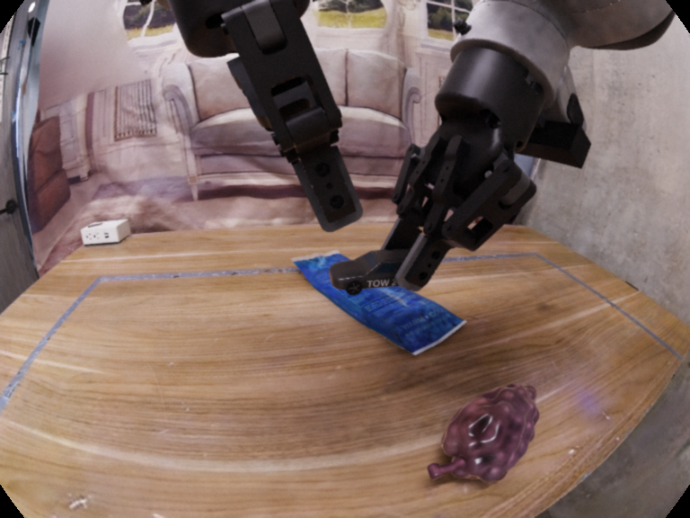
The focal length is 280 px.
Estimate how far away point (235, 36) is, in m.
0.069
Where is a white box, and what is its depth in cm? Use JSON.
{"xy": [106, 227], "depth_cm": 55.3}
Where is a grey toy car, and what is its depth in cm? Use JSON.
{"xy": [345, 277], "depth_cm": 18.8}
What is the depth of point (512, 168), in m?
0.122
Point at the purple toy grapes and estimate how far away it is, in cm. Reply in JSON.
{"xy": [481, 427], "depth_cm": 16.3}
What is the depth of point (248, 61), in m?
0.075
